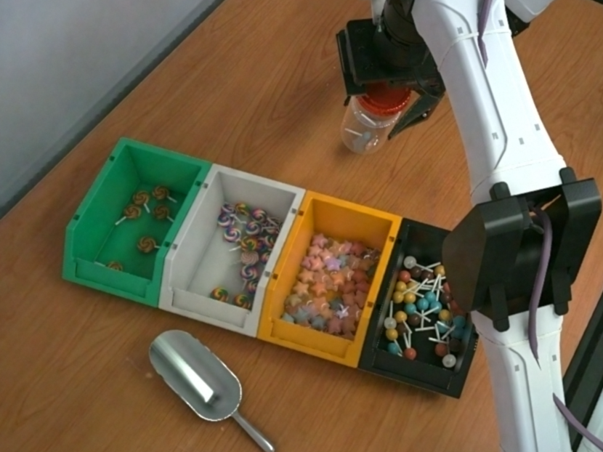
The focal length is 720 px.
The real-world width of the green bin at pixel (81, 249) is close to 12.1 cm.
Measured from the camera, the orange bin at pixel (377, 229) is 87.9 cm away.
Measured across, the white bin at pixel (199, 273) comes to 12.1 cm.
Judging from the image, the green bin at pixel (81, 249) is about 18.6 cm long.
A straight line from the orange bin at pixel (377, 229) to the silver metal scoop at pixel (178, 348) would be 27.2 cm long.
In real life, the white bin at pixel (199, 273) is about 18.6 cm long.
